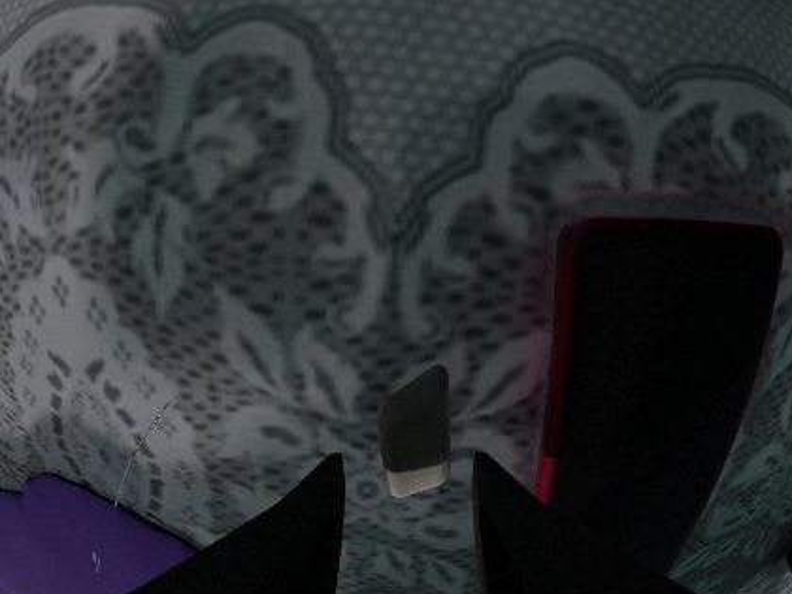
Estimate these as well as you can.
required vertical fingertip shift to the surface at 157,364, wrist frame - up 1 inch
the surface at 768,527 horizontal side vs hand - right
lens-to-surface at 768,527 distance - 6 inches
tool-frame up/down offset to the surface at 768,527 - down 3 inches
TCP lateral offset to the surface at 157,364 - left 3 inches
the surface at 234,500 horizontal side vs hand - left
